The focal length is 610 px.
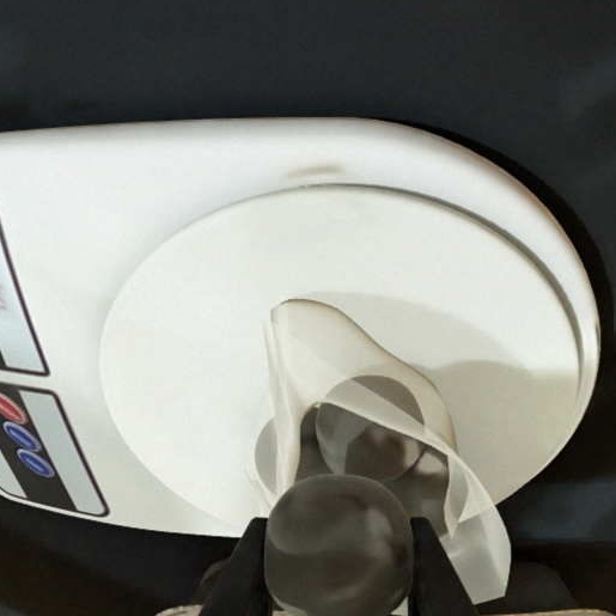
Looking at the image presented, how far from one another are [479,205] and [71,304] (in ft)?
0.374

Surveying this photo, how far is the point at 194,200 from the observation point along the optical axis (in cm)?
14.4

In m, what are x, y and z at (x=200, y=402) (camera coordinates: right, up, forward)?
(-0.031, -0.027, 0.173)

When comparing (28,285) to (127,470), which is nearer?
(28,285)

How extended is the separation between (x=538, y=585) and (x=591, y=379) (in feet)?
0.443

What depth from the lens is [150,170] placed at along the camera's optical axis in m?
0.140

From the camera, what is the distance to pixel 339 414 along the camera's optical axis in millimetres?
145

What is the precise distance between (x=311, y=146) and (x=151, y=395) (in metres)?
0.087

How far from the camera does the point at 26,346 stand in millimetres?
179

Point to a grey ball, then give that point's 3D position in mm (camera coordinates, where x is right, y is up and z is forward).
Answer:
(312,575), at (0, -46, 97)

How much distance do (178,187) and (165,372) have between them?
54 mm

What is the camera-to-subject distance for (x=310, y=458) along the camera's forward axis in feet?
0.493

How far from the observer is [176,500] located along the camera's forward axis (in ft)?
0.714

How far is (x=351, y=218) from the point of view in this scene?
0.445 ft

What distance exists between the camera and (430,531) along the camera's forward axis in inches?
4.18

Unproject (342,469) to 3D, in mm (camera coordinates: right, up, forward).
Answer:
(8, -39, 145)

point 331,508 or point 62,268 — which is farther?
point 62,268

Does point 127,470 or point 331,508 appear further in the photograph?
point 127,470

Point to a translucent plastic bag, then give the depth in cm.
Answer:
(359,379), 13.3 cm
